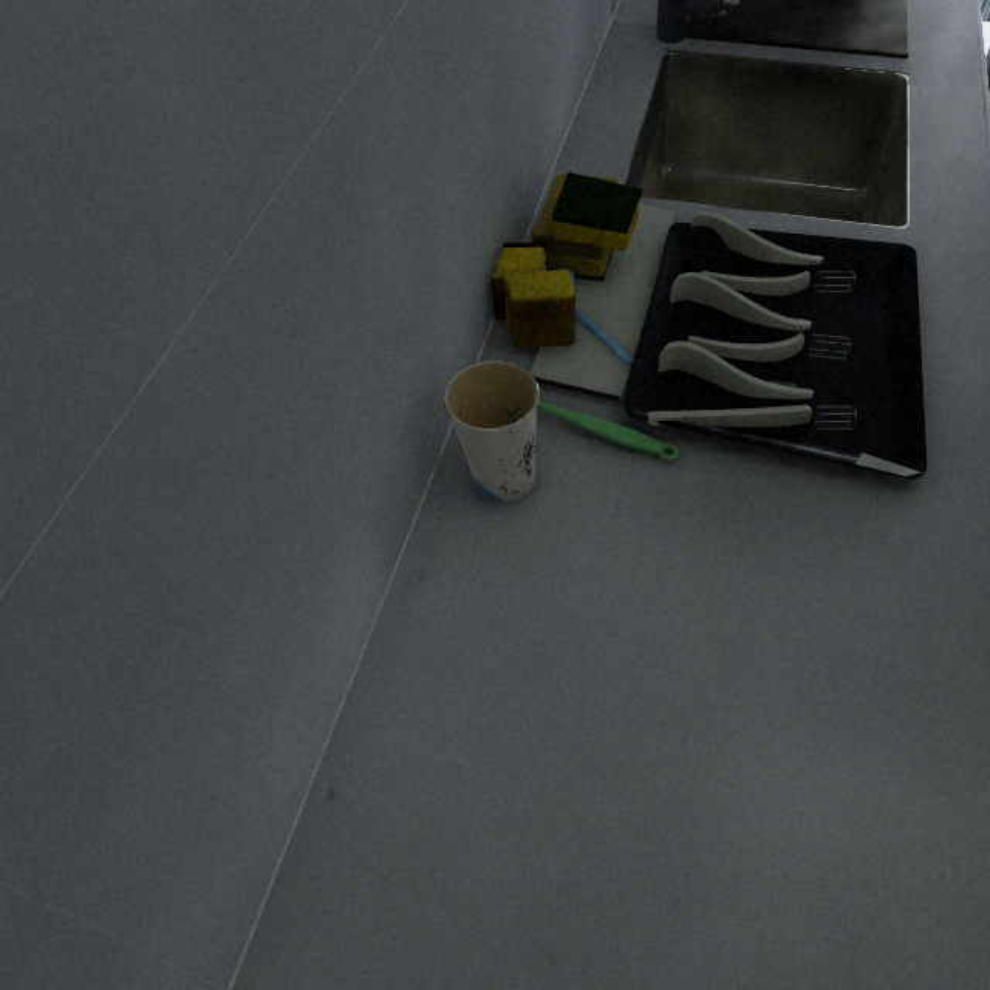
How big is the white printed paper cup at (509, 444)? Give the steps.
Real size ≈ 13.9 cm
Endpoints: (478, 363), (528, 491)
Apparent size = √((528 − 478)² + (491 − 363)²) = 137 px
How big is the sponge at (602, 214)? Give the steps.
Real size ≈ 9.5 cm
Endpoints: (556, 204), (637, 222)
Apparent size = √((637 − 556)² + (222 − 204)²) = 83 px
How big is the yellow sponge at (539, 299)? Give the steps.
Real size ≈ 8.3 cm
Endpoints: (538, 270), (542, 346)
Apparent size = √((542 − 538)² + (346 − 270)²) = 76 px
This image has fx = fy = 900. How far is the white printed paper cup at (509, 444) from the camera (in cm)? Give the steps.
Depth = focal length × real size ÷ apparent size = 900 × 13.9 ÷ 137 = 91.3 cm
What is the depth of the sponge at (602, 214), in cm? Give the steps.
Depth = focal length × real size ÷ apparent size = 900 × 9.5 ÷ 83 = 103.0 cm
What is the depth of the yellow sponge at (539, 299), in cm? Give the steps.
Depth = focal length × real size ÷ apparent size = 900 × 8.3 ÷ 76 = 98.3 cm
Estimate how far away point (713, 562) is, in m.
0.87
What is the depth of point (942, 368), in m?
1.01
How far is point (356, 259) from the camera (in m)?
0.67
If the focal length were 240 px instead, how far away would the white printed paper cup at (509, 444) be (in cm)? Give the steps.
Depth = focal length × real size ÷ apparent size = 240 × 13.9 ÷ 137 = 24.4 cm
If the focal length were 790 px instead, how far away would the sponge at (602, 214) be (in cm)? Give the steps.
Depth = focal length × real size ÷ apparent size = 790 × 9.5 ÷ 83 = 90.4 cm
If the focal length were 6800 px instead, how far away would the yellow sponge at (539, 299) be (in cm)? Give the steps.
Depth = focal length × real size ÷ apparent size = 6800 × 8.3 ÷ 76 = 742.6 cm
